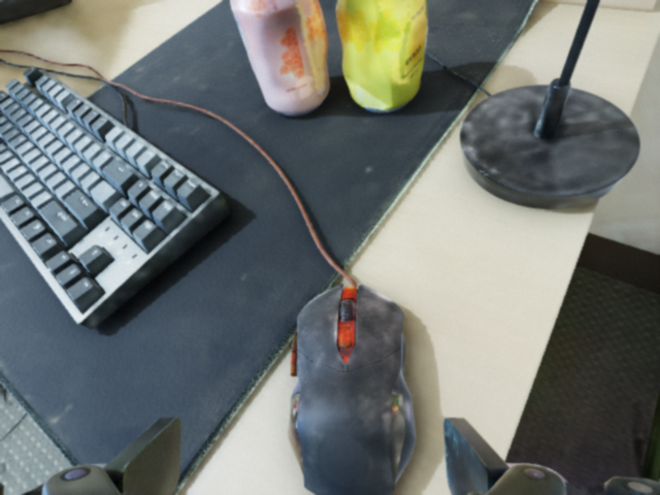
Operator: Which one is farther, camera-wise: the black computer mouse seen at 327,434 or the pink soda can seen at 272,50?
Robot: the pink soda can
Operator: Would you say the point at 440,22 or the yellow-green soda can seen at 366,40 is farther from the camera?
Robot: the point at 440,22
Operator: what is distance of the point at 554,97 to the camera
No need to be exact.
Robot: around 11 in
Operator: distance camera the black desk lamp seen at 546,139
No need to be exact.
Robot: around 12 in
